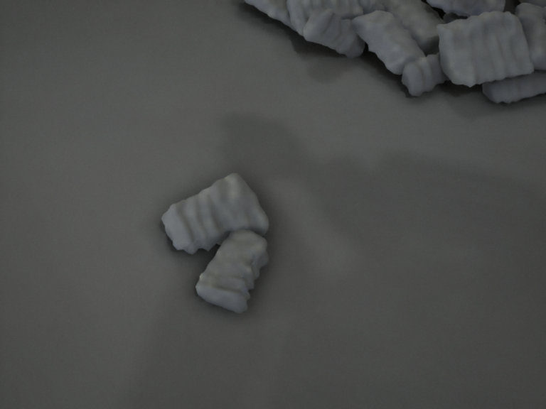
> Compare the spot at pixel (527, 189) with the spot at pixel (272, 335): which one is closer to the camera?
the spot at pixel (272, 335)
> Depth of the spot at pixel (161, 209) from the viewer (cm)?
21.9 centimetres
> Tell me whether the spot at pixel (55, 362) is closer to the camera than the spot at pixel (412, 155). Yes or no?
yes
